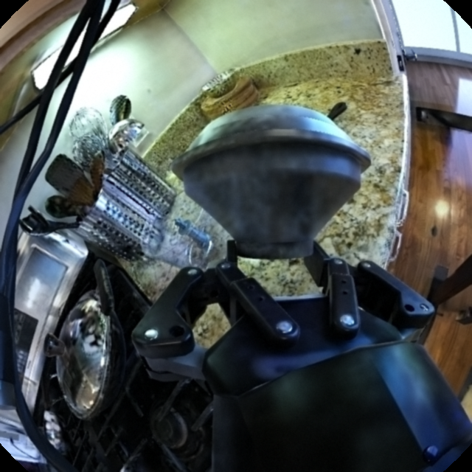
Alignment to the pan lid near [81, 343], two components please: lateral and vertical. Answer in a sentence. I'd say 11.2 inches to the left and 7.5 inches down.
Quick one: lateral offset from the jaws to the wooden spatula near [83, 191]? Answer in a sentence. My estimate is 13.4 inches to the left.
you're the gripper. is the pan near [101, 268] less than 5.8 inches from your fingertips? No.
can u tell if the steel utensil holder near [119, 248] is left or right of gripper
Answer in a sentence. Pretty sure it's left.
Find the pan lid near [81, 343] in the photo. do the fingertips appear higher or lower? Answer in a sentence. The fingertips are higher in the photo.
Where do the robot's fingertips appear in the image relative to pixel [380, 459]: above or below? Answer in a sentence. The robot's fingertips appear above pixel [380, 459] in the image.
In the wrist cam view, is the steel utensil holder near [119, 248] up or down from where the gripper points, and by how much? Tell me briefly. Just 4.3 inches down.
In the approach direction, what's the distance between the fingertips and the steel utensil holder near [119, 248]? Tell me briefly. 9.0 inches along the approach axis.
